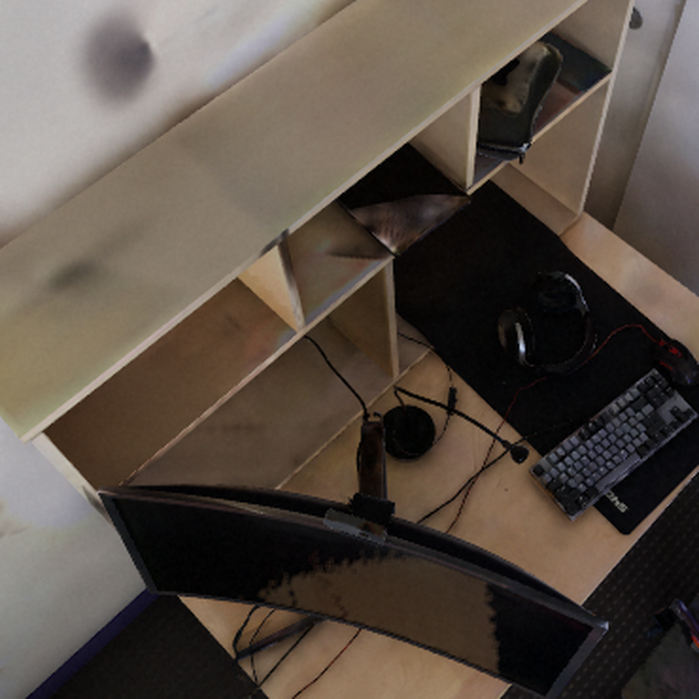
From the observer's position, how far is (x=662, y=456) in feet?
6.288

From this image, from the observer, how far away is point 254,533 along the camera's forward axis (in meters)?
1.422

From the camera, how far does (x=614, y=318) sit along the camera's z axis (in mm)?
2065

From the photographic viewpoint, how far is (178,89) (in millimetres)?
1395

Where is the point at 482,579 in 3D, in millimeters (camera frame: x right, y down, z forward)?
(182, 313, 1304)

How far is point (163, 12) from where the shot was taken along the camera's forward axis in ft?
4.190

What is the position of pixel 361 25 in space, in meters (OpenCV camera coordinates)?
(0.020, -0.503, 1.472)

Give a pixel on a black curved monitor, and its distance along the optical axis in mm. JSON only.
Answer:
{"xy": [548, 628], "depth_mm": 1350}

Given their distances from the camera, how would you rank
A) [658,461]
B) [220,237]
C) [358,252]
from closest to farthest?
[220,237] < [358,252] < [658,461]

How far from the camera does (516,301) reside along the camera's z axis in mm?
2098

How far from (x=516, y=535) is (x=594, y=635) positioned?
1.892 feet

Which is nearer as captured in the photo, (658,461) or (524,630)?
(524,630)

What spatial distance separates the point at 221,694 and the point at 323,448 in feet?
2.963

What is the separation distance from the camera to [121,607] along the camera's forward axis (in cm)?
251.0

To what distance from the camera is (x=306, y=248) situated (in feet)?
5.312

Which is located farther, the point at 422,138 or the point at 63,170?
the point at 422,138

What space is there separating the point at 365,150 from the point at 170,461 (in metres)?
0.882

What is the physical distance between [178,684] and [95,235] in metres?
1.578
